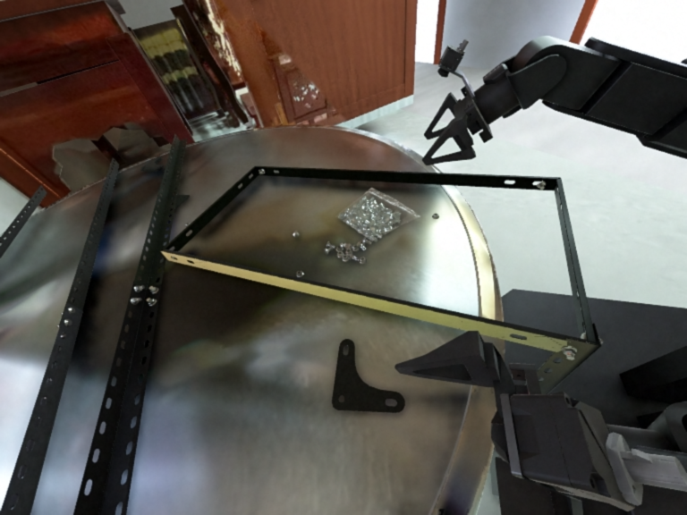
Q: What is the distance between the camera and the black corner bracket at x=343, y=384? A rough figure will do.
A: 26 centimetres
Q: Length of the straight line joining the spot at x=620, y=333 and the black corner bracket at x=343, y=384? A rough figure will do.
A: 88 centimetres
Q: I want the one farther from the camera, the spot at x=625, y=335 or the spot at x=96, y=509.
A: the spot at x=625, y=335
